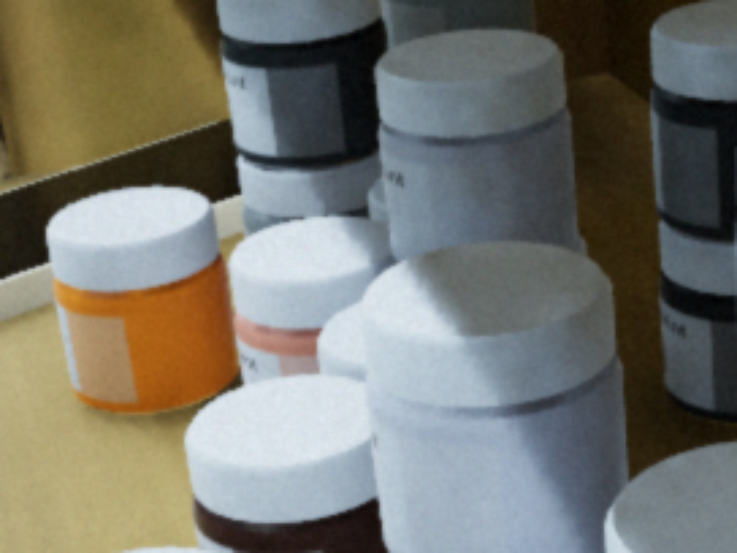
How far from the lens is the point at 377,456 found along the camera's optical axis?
0.388 m

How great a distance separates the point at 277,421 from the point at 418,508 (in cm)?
8.4

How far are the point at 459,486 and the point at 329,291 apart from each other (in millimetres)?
166

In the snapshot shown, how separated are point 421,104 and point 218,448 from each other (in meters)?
0.105

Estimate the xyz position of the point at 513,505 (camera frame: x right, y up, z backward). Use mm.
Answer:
(26, -41, -373)

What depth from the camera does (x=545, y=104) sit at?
0.508 meters

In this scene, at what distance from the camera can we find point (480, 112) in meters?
0.501

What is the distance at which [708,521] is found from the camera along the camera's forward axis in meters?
0.294

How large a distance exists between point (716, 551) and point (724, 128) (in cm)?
24.0

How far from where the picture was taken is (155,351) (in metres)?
0.581

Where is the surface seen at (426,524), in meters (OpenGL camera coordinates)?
(0.011, -0.045, -0.381)

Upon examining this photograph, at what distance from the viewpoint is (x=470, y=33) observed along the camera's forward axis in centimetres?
53.4

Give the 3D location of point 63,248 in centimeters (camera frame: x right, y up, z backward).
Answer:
(-8.2, 0.7, -57.7)

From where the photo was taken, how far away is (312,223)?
569mm

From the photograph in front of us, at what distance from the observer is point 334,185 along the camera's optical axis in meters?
0.609

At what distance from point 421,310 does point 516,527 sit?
0.140ft

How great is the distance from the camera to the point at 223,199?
71.3 cm
